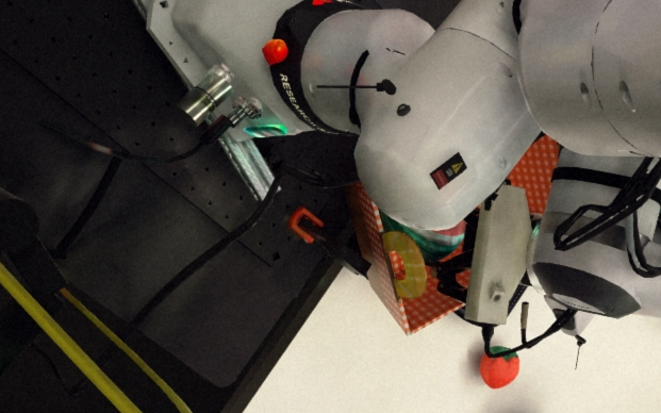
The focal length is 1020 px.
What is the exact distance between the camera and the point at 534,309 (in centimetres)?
138.4

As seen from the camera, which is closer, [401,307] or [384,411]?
[401,307]

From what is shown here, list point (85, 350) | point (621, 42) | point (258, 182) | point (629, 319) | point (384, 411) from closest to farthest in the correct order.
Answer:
point (621, 42), point (258, 182), point (384, 411), point (629, 319), point (85, 350)

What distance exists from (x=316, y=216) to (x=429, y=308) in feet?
0.540

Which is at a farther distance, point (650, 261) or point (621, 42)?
point (650, 261)

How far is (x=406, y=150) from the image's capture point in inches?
27.68

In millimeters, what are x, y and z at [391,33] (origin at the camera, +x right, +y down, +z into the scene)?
(50, -141, 832)

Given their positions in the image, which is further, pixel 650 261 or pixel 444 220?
pixel 650 261

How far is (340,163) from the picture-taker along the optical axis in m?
1.142

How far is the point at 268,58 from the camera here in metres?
0.905

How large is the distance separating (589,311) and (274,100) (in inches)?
13.74

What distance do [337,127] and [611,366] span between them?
753 mm

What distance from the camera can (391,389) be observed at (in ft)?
4.206

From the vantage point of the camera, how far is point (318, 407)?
1232 millimetres

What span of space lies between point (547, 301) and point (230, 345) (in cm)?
34.7

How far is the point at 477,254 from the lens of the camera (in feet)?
3.178

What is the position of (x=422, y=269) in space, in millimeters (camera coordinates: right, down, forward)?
(97, 67, 1075)

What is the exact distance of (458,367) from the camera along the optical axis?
133.1cm

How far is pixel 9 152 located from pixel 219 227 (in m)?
0.234

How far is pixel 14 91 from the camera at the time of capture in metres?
0.964

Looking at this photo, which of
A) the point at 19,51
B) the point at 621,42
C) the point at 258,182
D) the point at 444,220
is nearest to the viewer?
the point at 621,42

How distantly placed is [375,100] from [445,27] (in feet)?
0.245

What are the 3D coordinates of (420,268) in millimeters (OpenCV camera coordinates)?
(96, 66, 1075)
